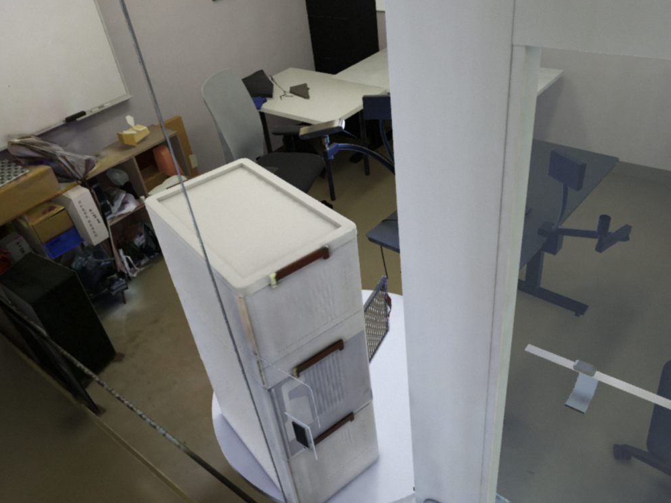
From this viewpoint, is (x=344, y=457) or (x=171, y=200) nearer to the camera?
(x=171, y=200)

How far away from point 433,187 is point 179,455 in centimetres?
227.0

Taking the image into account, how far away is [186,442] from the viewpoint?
2.61 meters

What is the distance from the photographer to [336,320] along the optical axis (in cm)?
123.0

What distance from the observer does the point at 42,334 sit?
246.5 cm

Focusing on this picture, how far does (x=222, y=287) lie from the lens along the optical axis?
3.596 feet

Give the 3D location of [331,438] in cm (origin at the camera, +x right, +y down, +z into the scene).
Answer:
(-0.9, 48.3, 142.1)

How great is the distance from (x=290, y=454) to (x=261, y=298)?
1.597 feet

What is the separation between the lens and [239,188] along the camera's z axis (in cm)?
134.7

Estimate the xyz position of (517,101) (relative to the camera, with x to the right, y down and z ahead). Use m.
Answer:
(0.192, -0.158, 0.582)

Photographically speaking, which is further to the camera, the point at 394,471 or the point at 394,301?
the point at 394,301

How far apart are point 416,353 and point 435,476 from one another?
13.77 inches

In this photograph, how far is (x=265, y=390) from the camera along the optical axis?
119.3 cm

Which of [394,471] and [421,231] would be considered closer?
[421,231]

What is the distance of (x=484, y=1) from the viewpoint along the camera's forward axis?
0.55 meters

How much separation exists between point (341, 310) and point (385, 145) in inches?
41.15

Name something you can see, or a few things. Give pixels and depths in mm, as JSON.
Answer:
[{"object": "office chair", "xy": [304, 175], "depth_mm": 3430}]

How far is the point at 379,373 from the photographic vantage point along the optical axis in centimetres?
187.4
